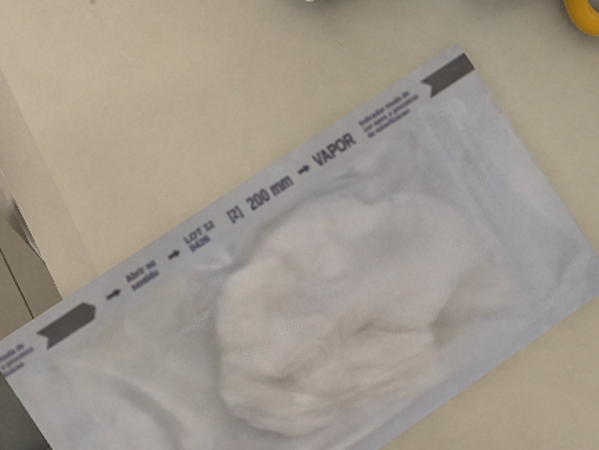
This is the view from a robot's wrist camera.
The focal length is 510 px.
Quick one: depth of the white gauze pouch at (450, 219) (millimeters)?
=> 163 millimeters
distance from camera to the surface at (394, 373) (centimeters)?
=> 15.7 centimeters
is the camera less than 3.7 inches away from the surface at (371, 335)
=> No
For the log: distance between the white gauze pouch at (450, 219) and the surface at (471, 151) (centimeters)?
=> 2.4 centimeters
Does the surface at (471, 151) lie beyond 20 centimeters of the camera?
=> No
